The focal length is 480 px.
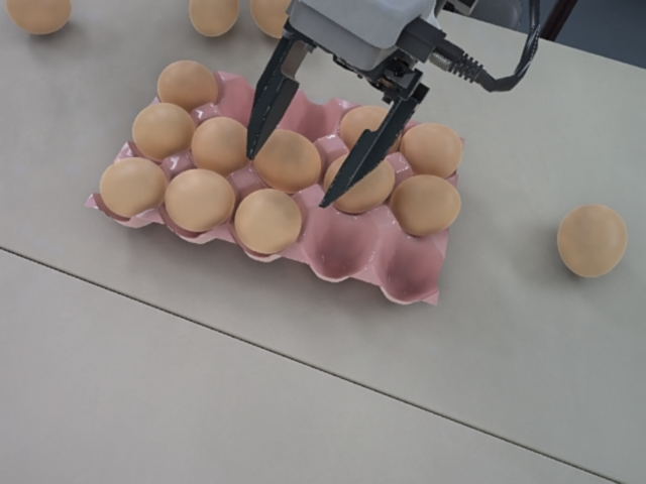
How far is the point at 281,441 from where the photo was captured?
0.288 meters

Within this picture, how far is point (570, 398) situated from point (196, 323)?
25.0 cm

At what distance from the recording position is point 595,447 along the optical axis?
0.982ft

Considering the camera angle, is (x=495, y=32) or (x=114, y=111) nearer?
(x=114, y=111)

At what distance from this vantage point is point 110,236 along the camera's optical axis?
346mm

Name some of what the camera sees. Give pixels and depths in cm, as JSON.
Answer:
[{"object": "egg", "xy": [259, 226], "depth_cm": 29.2}]

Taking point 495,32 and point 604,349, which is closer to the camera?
point 604,349

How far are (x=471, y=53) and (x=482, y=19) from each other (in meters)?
0.225

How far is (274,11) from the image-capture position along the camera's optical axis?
0.428 m

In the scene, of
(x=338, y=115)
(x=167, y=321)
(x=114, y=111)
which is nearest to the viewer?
(x=167, y=321)

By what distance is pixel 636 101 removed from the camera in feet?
1.495

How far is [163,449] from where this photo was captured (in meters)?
0.281

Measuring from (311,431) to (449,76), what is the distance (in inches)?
13.34

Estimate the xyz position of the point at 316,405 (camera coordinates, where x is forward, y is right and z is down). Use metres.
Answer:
(0.299, -0.004, 0.101)

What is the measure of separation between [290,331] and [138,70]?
0.906 ft

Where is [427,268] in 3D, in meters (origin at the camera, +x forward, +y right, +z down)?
(0.332, 0.072, 0.018)

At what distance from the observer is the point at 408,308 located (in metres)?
0.336

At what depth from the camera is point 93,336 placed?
31.0 cm
